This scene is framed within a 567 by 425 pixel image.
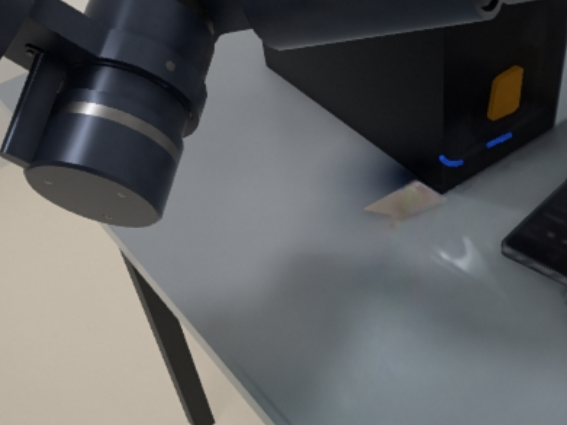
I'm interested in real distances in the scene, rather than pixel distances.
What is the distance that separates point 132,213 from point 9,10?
0.377 feet

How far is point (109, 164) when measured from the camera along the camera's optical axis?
1.149 feet

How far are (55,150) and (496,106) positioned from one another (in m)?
0.403

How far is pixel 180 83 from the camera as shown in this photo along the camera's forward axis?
14.89 inches

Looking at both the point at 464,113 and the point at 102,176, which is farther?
the point at 464,113

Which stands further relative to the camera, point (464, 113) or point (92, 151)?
point (464, 113)

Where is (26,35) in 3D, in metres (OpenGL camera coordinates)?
(-0.125, 0.086, -0.362)

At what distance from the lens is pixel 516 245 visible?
1.942 feet

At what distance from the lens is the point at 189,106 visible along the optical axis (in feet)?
1.281

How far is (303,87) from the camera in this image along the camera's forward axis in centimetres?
80.6

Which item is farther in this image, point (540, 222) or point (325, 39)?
point (540, 222)

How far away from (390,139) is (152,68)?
1.200ft

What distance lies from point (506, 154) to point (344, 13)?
15.17 inches

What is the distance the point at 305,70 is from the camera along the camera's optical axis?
78.4cm

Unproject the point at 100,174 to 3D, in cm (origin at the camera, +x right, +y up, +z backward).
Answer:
(-8.6, 1.8, -34.9)

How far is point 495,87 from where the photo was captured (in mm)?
623

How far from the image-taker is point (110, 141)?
0.354 meters
